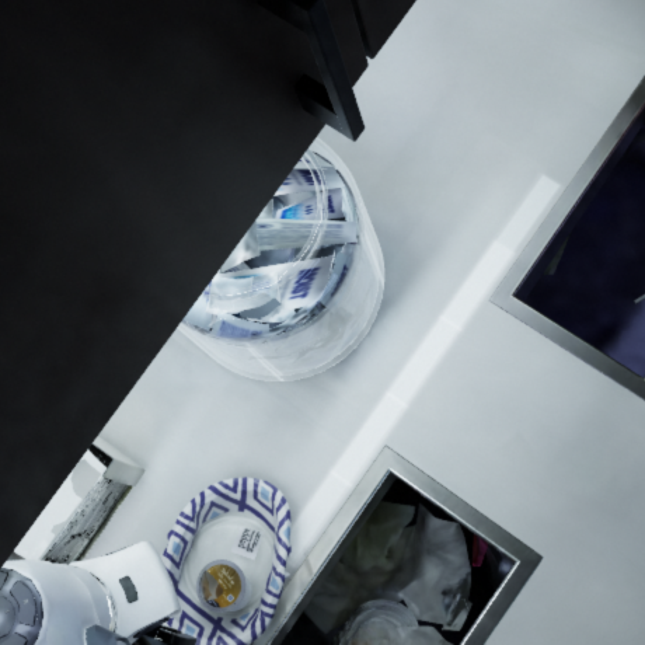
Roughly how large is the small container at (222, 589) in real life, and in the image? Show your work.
True size ≈ 5.3 cm
Edge pixels: (196, 586), (250, 586)
Size in pixels = 250 - 196 = 54 px
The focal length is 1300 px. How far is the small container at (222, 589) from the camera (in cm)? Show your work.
Depth = focal length · true size / size in pixels = 1300 · 5.3 / 54 = 127.6 cm
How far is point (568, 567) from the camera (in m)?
1.237
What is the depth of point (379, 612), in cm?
141.9
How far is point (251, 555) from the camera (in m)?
1.288
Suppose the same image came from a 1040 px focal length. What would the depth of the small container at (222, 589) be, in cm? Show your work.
Depth = focal length · true size / size in pixels = 1040 · 5.3 / 54 = 102.1 cm
